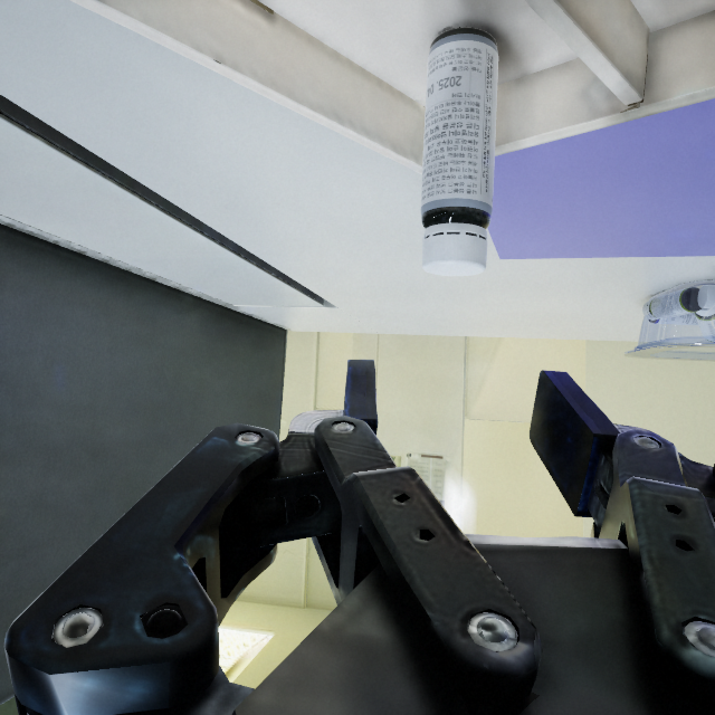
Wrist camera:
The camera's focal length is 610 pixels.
finger-to-grey banded bottle at (465,104) gap - 94 mm
point (671,120) relative offset (hand frame) - 106 mm to the right / 70 mm up / 118 mm forward
lateral correction for point (579,249) - 147 mm to the right
hand lateral shift for point (656,87) - 68 mm to the right
point (579,249) distance along gripper axis - 308 mm
gripper-frame up/down to point (656,87) - 80 mm up
